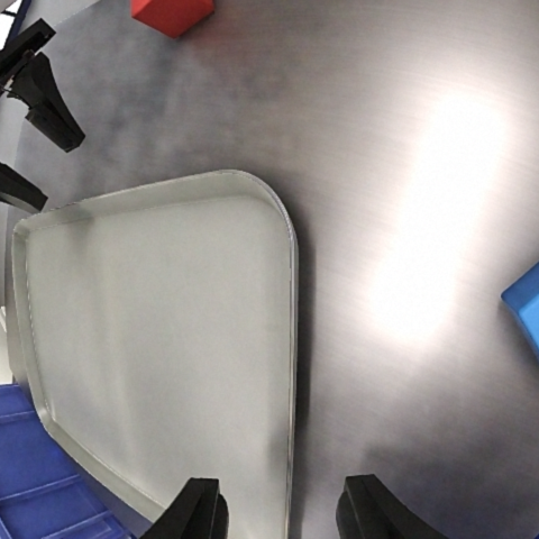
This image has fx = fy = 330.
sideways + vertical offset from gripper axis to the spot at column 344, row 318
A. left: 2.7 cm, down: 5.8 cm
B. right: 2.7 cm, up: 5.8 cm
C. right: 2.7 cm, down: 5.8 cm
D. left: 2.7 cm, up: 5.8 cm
B
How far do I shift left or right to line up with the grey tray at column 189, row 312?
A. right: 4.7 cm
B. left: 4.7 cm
B
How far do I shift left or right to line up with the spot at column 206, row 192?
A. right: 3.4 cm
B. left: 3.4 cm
B
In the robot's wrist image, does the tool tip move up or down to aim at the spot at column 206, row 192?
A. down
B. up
B
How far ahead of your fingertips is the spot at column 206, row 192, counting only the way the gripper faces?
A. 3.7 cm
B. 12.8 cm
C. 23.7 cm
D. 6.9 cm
D
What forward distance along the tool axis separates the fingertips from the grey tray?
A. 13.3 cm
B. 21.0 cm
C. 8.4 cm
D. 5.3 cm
C
